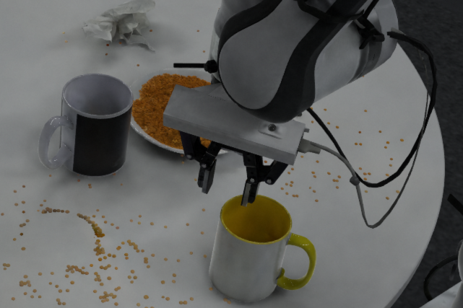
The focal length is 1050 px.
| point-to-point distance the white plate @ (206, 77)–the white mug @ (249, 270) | 0.42m |
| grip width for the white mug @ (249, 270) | 0.12m |
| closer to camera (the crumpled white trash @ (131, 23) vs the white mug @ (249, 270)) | the white mug |
